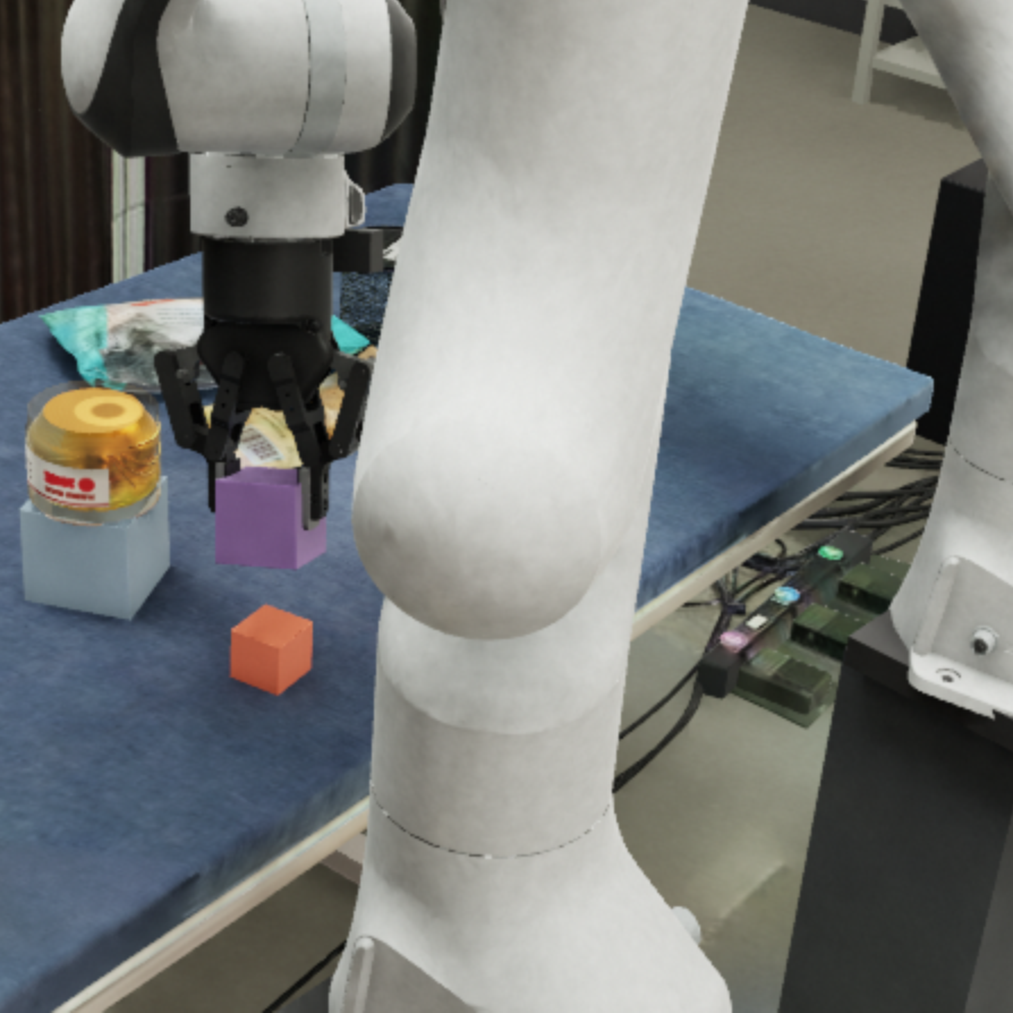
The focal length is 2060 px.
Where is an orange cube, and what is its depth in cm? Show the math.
Pixel: (282, 656)
Edge pixels: (231, 634), (310, 664)
Span in the image = sqrt((310 - 231)^2 + (664 - 634)^2) = 85 px
Real span: about 5.3 cm
Distance from the camera = focal length * real span / span in the image = 2060 * 5.3 / 85 = 128.4 cm
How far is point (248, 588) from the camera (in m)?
1.344
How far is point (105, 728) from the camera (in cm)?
119.8
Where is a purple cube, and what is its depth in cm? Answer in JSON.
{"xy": [268, 497], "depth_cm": 120.5}
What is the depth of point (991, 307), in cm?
124.3
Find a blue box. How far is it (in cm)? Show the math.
Pixel: (116, 565)
Edge pixels: (22, 553), (169, 547)
Span in the image = sqrt((169 - 22)^2 + (553 - 547)^2) = 147 px
Real span: about 9.6 cm
Distance from the camera = focal length * real span / span in the image = 2060 * 9.6 / 147 = 134.5 cm
